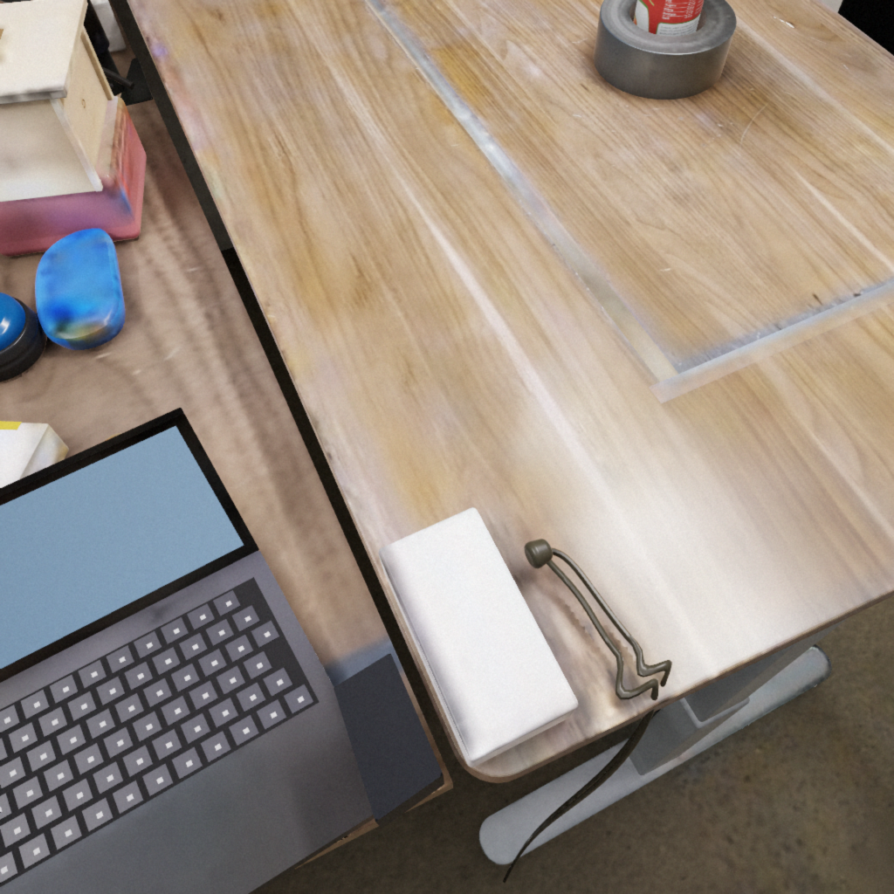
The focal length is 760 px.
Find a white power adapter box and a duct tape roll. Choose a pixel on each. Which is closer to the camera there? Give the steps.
White power adapter box: at (485, 663), depth ≈ 45.1 cm
Duct tape roll: at (630, 54), depth ≈ 77.2 cm
Compare the depths: 45.1 < 77.2
Answer: white power adapter box
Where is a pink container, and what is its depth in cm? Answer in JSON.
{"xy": [71, 214], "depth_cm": 78.3}
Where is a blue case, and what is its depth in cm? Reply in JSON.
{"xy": [64, 303], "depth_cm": 74.2}
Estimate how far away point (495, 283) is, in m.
0.670
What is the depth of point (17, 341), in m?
0.716
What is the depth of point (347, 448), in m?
0.584
